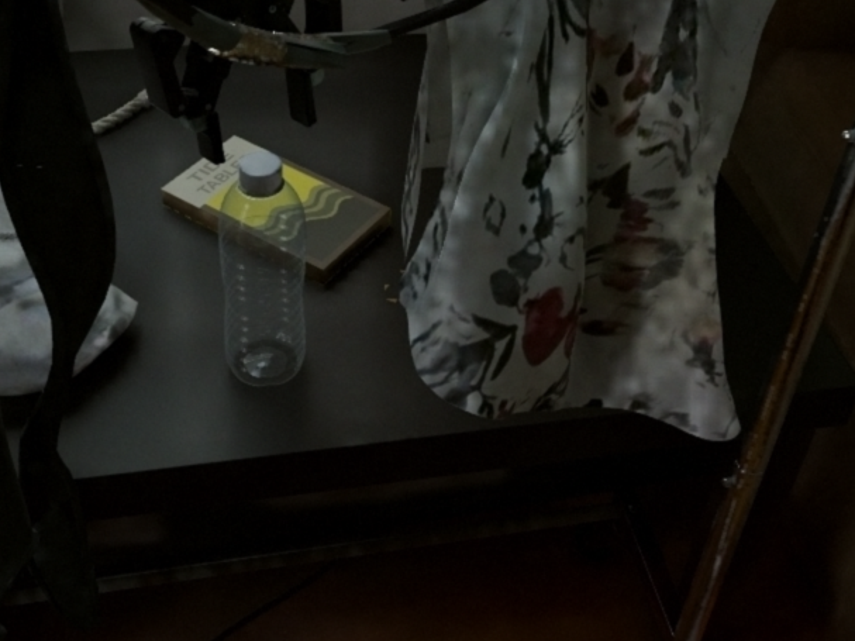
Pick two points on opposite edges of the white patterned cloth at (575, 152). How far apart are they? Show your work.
True span ~ 17.9 cm
Edges: (412, 130), (718, 173)
Apparent span = sqrt((718 - 412)**2 + (173 - 130)**2) = 309 px
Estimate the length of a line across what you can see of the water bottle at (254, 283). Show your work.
True span ~ 5.8 cm
Edges: (222, 283), (304, 283)
Apparent span = 304 - 222 = 82 px
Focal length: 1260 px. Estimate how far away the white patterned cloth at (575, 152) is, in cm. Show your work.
Depth = focal length * true span / apparent span = 1260 * 17.9 / 309 = 73.0 cm
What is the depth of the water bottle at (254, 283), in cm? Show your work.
Depth = focal length * true span / apparent span = 1260 * 5.8 / 82 = 89.1 cm
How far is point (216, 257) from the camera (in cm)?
106.8
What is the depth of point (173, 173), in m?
1.148
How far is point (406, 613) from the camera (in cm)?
133.8
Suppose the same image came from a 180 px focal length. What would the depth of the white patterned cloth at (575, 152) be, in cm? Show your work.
Depth = focal length * true span / apparent span = 180 * 17.9 / 309 = 10.4 cm
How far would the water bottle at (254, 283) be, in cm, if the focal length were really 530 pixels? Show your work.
Depth = focal length * true span / apparent span = 530 * 5.8 / 82 = 37.5 cm
